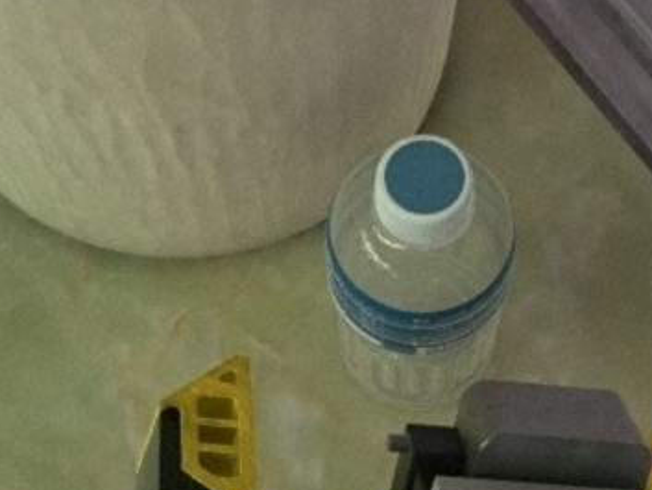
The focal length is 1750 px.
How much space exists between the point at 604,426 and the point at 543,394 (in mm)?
17

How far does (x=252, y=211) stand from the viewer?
0.666m

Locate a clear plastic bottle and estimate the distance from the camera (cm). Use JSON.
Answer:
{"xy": [409, 330], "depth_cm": 57.8}

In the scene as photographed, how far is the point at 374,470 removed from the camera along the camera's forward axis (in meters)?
0.677

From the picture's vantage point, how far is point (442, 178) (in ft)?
1.760

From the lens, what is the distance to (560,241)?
0.707 metres

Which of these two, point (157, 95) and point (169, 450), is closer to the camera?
point (169, 450)

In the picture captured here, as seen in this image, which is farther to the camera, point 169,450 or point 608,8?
point 608,8

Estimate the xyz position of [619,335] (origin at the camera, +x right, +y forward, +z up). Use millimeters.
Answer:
(117, 693, -36)

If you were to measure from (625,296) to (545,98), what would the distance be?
92 mm

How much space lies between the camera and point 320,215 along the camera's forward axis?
70.3 cm

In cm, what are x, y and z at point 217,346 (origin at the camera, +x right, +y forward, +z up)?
(-4.3, 69.7, -4.0)

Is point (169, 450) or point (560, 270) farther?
point (560, 270)

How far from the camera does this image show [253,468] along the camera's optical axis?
454 millimetres

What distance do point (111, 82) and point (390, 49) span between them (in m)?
0.109

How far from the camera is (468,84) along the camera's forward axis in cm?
73.3

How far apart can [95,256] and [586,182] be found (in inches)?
7.96

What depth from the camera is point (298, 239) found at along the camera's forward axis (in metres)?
0.711
